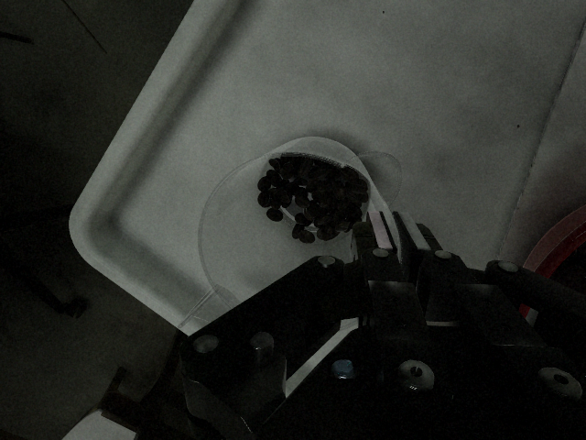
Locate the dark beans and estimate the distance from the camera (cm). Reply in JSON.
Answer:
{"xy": [293, 190], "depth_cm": 22.2}

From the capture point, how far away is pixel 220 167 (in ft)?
0.783

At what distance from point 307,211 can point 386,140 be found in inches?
2.44

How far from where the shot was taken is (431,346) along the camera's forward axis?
7.5 cm

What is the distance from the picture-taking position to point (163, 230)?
0.263 metres

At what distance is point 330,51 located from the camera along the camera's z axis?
0.203 m

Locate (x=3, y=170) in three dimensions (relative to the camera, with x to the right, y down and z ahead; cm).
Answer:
(-87.4, -14.8, 112.8)

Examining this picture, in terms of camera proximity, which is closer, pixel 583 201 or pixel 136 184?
pixel 583 201

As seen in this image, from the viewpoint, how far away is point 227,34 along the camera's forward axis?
0.676 ft

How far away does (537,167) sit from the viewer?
0.206 m

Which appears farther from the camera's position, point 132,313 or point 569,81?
point 132,313

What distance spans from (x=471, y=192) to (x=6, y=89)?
4.088 feet

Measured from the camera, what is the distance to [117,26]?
3.009 ft

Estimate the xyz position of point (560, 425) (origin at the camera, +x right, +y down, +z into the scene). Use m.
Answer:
(0.046, 0.035, 0.064)

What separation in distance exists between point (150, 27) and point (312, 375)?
1027 millimetres

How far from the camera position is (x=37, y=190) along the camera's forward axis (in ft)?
3.728

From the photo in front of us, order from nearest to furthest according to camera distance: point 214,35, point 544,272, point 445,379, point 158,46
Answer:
point 445,379 < point 544,272 < point 214,35 < point 158,46

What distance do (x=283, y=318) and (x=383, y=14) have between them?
0.170 m
